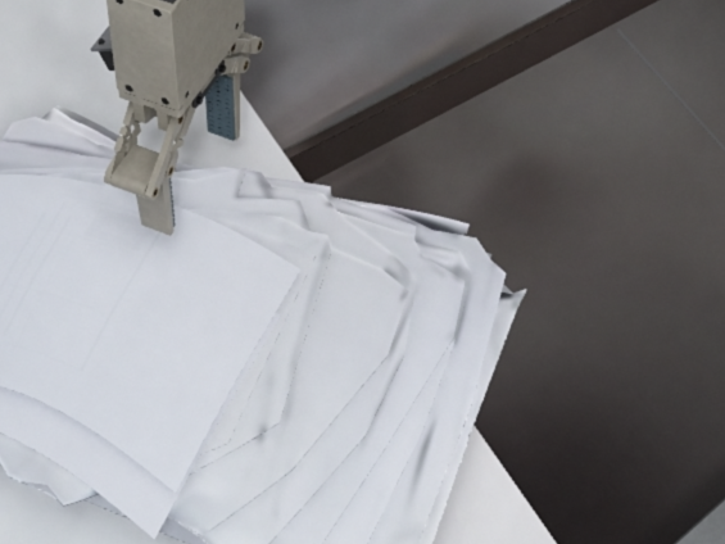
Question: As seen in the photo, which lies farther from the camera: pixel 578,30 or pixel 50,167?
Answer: Pixel 578,30

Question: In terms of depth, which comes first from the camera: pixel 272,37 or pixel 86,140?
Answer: Pixel 86,140

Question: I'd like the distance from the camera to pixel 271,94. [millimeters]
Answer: About 1825 mm

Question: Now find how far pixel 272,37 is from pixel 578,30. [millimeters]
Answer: About 478 mm

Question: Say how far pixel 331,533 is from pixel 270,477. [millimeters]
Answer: About 48 mm

